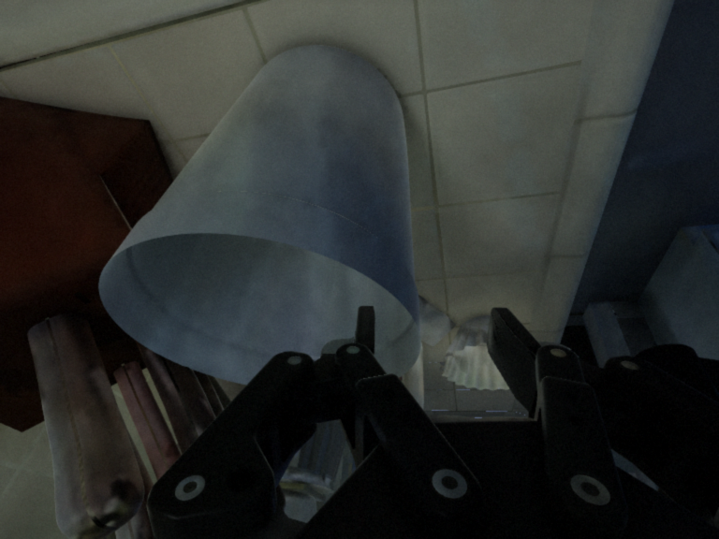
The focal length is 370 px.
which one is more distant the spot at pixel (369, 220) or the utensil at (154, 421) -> The utensil at (154, 421) is the farther one.
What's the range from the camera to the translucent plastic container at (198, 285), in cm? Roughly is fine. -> Approximately 23 cm.
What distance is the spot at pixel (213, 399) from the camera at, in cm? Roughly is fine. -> I'd estimate 21 cm.
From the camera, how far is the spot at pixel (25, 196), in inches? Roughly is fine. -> I'd say 9 in.
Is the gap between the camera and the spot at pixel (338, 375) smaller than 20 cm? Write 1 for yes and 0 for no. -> 1
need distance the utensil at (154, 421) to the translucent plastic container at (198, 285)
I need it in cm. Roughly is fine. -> It's about 9 cm.
